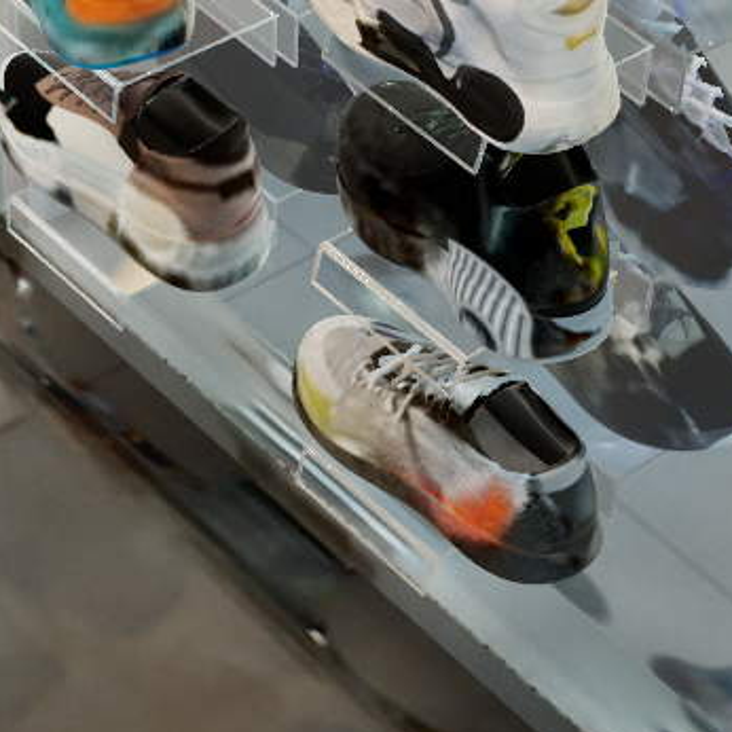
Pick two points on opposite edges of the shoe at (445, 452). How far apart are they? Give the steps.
Actual size ≈ 10.3 cm
Edges: (406, 505), (507, 369)
Size in the image = √((507 - 406)² + (505 - 369)²) = 169 px
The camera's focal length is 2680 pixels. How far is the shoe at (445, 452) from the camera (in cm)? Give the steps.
Distance from the camera = focal length · actual size / size in the image = 2680 · 10.3 / 169 = 163.3 cm
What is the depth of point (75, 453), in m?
1.929
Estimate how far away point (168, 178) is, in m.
1.692
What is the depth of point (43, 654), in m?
1.795
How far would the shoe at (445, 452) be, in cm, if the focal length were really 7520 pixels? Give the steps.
Distance from the camera = focal length · actual size / size in the image = 7520 · 10.3 / 169 = 458.3 cm
